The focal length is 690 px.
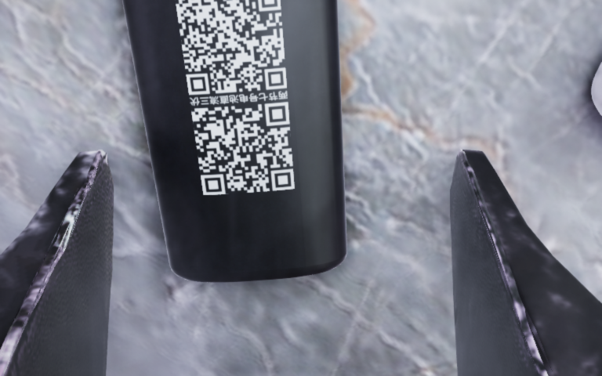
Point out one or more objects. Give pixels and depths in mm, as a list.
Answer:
- black remote control (270, 137): 136 mm

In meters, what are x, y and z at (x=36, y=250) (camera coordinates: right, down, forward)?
(-0.042, 0.010, 0.110)

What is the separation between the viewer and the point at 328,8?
0.417ft

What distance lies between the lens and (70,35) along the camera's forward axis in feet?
0.466

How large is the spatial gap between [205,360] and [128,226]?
1.72 inches

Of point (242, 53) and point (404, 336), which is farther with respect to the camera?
point (404, 336)

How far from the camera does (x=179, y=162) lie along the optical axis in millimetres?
138

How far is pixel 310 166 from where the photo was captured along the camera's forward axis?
0.458 feet

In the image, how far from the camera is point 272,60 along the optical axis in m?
0.129

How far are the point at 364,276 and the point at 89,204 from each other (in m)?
0.072

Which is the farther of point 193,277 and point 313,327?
point 313,327

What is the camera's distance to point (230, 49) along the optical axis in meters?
0.127

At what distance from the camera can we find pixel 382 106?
149mm

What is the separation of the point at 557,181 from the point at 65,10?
11.4 centimetres

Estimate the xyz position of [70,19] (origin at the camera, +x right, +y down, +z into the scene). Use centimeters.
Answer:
(-4.7, -3.4, 14.1)

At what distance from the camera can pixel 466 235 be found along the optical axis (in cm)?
12.9

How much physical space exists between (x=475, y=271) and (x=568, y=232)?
53 mm

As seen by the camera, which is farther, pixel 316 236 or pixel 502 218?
pixel 316 236
